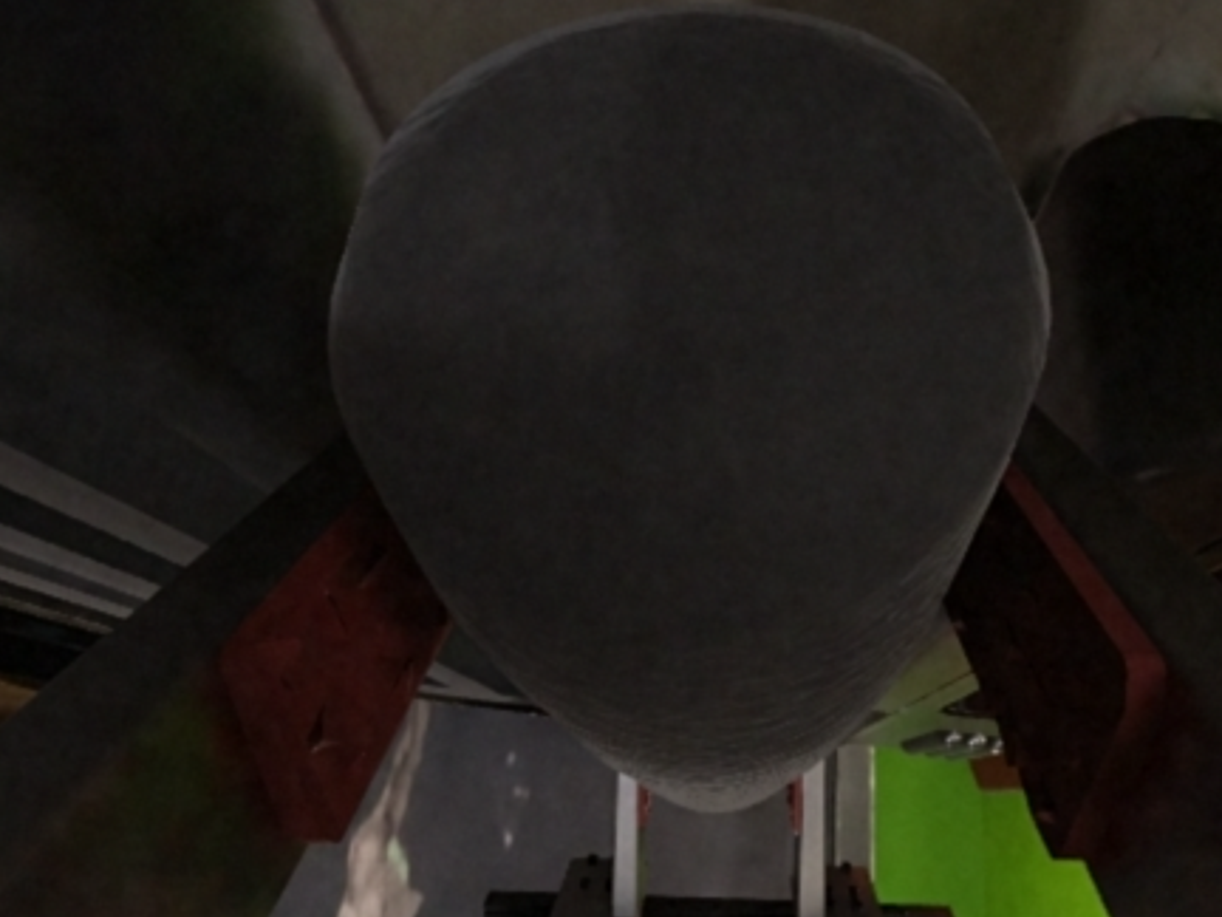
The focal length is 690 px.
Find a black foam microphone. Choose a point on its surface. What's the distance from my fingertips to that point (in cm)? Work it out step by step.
Where the fingertips would meet: pixel (706, 449), depth ≈ 7.4 cm
Black foam microphone: pixel (683, 227), depth ≈ 3.2 cm
Ahead = object depth - fingertip depth = 3.2 - 7.4 = -4.2 cm
Right of the fingertips ≈ -0.1 cm
Down from the fingertips ≈ -0.9 cm
Straight-line distance = √(ahead² + right² + down²) = √((-4.2)² + (-0.1)² + (-0.9)²) = 4.3 cm
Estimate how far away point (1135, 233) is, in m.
0.062
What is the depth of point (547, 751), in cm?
41.7
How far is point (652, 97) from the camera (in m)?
0.036
